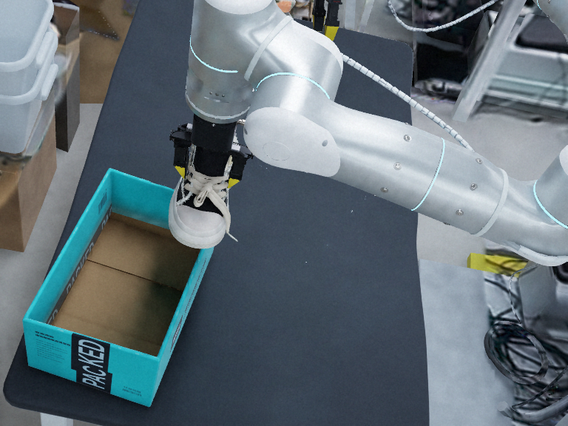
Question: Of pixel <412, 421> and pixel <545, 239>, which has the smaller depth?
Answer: Pixel <545, 239>.

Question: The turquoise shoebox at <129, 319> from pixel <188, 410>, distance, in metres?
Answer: 0.20 metres.

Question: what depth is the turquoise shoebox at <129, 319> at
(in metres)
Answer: 1.42 metres.

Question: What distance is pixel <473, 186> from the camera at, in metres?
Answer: 0.98 metres.

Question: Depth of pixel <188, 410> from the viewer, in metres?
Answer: 1.33 metres.

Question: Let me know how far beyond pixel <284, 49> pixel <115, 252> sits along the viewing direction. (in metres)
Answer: 0.51 metres.

